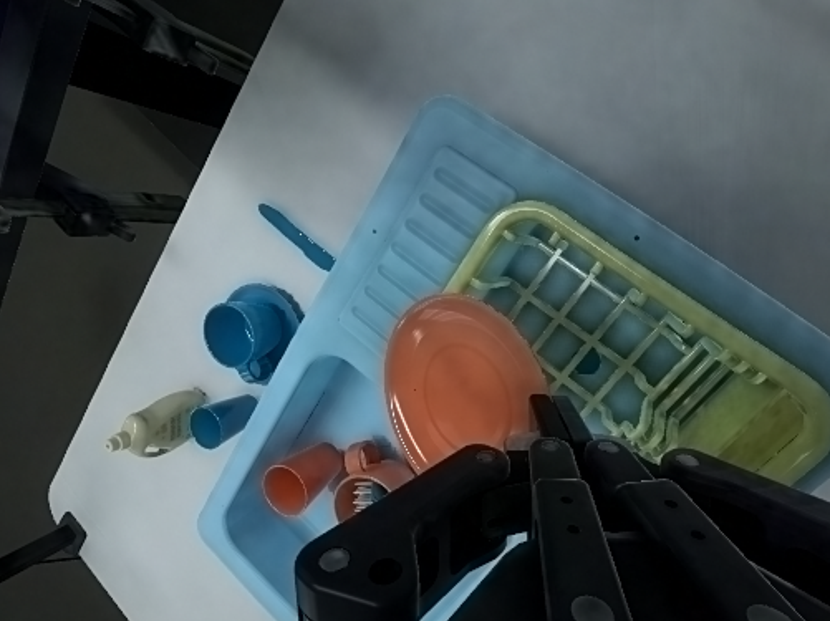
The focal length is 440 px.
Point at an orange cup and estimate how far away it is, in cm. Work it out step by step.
Location: (307, 479)
Endpoints: (285, 458), (320, 493)
Size in pixels = sqrt((320 - 285)^2 + (493 - 458)^2) = 49 px
Actual size: about 3.7 cm
Depth = focal length * actual size / size in pixels = 440 * 3.7 / 49 = 33.2 cm
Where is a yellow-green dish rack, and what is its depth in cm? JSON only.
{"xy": [754, 401], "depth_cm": 20.5}
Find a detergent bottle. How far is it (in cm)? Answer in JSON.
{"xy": [164, 416], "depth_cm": 43.0}
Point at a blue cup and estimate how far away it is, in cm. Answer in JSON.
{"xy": [204, 428], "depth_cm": 42.3}
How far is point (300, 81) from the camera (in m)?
0.38
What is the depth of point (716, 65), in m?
0.27
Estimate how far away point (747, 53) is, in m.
0.26
